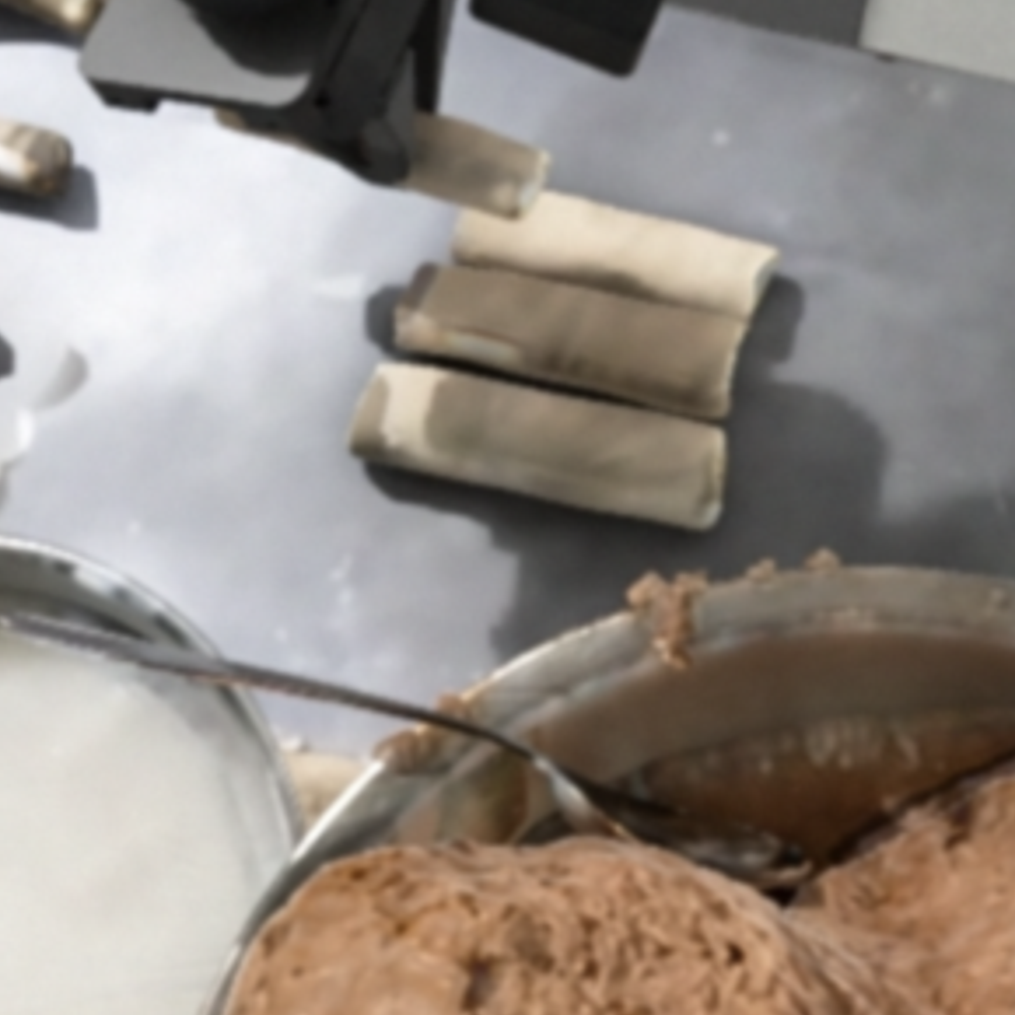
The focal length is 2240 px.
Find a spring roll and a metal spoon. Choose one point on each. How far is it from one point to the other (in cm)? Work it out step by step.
Spring roll: pixel (467, 162), depth: about 60.6 cm
Metal spoon: pixel (638, 824), depth: about 50.9 cm
Gap across the image: about 15.9 cm
Depth gap = 60.6 - 50.9 = 9.7 cm
Distance = sqrt(gap across the image^2 + depth gap^2) = sqrt(15.9^2 + 9.7^2) = 18.6 cm
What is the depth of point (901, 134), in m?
0.694
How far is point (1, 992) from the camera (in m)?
0.531
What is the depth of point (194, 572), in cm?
63.6
